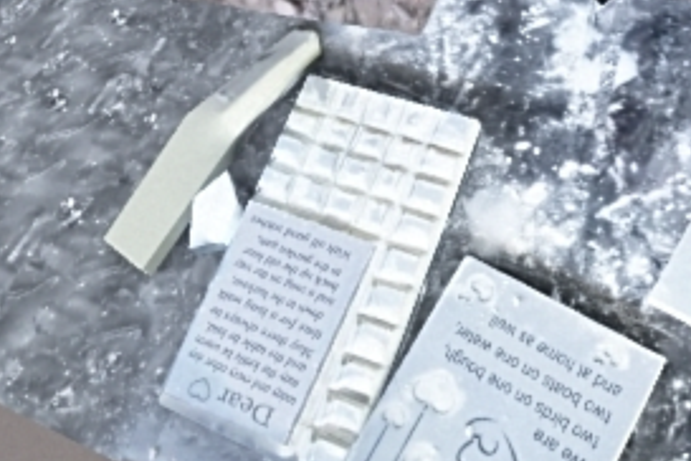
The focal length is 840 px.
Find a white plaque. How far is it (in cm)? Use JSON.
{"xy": [279, 350], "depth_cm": 63.3}
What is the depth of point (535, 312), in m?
0.606
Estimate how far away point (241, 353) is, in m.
0.639
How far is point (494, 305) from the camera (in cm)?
61.6
